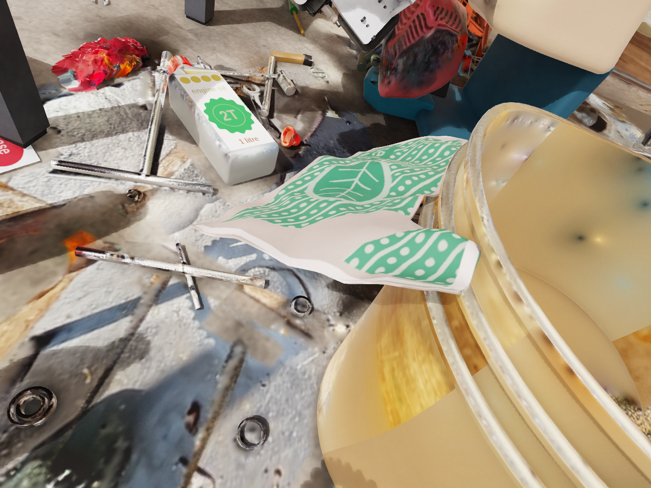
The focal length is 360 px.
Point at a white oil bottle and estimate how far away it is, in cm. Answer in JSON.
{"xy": [190, 99], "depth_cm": 48.2}
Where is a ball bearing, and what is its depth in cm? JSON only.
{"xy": [17, 406], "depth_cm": 27.5}
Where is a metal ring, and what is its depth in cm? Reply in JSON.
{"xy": [237, 432], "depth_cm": 31.1}
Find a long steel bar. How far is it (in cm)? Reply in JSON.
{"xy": [90, 254], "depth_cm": 36.3}
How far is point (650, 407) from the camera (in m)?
0.274
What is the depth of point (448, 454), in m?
0.168
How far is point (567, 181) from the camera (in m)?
0.278
